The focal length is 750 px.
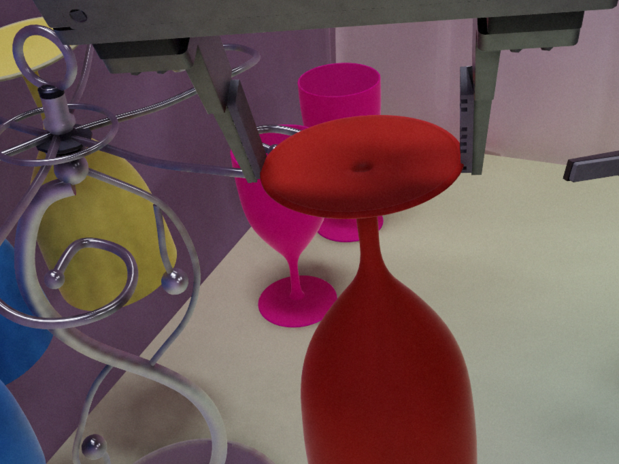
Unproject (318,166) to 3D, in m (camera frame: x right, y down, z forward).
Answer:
(0.003, -0.024, 0.280)

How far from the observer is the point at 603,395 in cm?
59.4

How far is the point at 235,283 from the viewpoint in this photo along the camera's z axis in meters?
0.752

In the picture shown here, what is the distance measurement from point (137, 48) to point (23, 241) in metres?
0.184

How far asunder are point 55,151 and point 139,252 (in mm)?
151

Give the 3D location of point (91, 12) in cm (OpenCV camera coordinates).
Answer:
(-5.6, -5.7, 19.5)

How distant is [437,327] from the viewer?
31.5 centimetres

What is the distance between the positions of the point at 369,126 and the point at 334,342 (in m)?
0.089

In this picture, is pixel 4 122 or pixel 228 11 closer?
pixel 228 11

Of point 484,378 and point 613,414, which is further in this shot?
point 484,378

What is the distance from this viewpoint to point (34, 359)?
1.436ft

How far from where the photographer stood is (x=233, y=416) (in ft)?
2.002

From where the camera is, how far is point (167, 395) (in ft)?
2.083

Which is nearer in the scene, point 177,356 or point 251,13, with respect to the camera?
point 251,13

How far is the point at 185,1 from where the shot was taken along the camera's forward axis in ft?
0.622

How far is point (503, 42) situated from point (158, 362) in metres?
0.532

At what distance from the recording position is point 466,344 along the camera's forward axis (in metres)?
0.653
